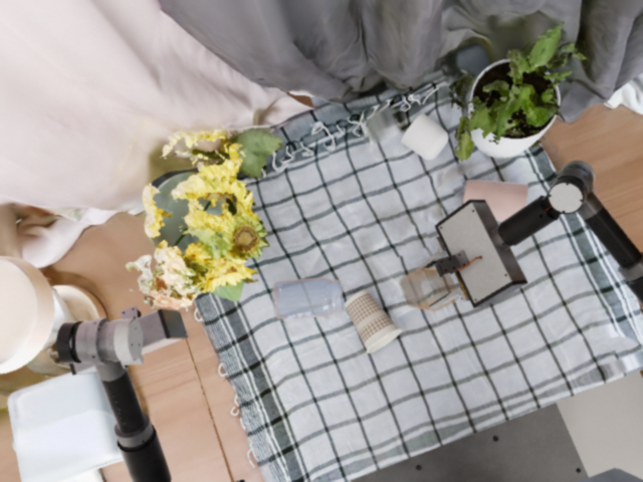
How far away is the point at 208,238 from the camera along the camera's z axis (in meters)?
1.04

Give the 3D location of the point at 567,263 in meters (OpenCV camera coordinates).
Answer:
(0.446, 0.041, 1.217)

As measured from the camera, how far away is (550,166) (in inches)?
49.11

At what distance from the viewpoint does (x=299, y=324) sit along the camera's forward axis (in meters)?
1.25

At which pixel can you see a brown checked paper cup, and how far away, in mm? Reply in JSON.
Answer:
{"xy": [381, 325], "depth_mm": 1170}

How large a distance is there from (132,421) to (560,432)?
3.378 feet

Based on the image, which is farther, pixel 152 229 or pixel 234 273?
pixel 234 273

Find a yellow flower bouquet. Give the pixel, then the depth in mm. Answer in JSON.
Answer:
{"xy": [181, 277], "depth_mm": 1040}

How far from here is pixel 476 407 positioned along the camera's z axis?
119.1cm

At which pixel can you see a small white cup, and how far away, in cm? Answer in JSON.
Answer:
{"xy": [429, 142], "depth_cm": 122.2}

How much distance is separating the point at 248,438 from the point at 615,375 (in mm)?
661

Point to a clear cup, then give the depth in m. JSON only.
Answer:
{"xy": [297, 291], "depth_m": 1.192}

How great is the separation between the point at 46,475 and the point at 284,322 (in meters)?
0.47

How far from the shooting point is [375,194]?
128.0cm

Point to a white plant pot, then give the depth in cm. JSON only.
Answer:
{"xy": [519, 103], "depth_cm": 104.7}

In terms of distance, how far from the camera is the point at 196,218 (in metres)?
1.04

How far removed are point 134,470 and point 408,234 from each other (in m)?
0.63

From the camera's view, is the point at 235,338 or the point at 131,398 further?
the point at 235,338

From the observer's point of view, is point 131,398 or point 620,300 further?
point 620,300

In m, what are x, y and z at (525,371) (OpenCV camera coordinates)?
(0.364, 0.231, 1.193)

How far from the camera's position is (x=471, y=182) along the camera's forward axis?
1212 mm

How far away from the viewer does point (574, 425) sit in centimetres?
186.9
